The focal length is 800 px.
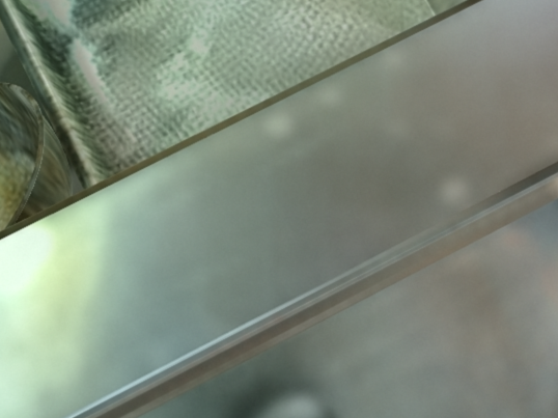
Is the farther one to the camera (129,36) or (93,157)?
(129,36)

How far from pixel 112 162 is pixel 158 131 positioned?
2.8 centimetres

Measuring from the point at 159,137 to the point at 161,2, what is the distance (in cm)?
7.4

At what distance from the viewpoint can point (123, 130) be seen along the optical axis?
409mm

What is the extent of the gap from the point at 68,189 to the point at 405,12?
0.668 ft

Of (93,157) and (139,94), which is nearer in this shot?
(93,157)

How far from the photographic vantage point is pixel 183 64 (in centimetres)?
41.8

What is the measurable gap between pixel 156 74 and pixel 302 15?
8.5 centimetres

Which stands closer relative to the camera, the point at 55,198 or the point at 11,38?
the point at 55,198

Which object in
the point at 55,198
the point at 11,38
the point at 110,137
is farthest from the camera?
the point at 110,137

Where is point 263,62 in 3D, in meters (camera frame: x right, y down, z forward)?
(-0.008, -0.077, 0.423)

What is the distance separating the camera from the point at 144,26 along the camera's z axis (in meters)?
0.420

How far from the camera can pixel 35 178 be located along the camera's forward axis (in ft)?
1.095

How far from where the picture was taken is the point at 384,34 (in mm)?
432

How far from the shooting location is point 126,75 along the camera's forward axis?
41.4cm

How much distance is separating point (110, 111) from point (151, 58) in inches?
1.40

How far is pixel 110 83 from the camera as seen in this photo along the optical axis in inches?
16.25

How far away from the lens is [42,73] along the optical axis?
1.237 feet

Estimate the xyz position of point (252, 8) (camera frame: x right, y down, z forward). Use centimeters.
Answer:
(-1.4, -10.7, 42.7)

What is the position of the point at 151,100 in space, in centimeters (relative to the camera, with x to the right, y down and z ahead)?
(-6.6, -5.6, 41.3)

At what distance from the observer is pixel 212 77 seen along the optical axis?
1.373ft

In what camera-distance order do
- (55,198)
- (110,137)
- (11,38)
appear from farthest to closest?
(110,137) → (11,38) → (55,198)

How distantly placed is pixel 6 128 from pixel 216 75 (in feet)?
0.361
